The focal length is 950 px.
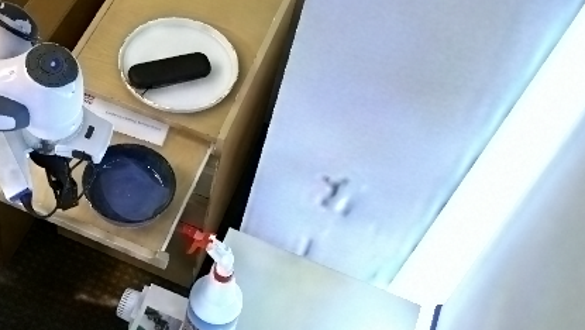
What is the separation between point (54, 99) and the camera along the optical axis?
1212 mm

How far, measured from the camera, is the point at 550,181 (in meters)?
1.316

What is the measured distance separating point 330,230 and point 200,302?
0.301m

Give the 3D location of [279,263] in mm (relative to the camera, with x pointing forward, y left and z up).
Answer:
(1804, 27, -181)

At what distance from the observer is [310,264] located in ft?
5.958

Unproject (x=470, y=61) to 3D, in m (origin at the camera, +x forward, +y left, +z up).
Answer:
(1.319, -0.234, 0.140)

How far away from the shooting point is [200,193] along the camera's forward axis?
2.141 meters

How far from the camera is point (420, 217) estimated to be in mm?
1617

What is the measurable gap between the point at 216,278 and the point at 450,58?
19.25 inches

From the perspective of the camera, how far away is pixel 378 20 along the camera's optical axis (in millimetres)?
1309

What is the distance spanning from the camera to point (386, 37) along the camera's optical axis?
1329 mm

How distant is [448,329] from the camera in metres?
1.617
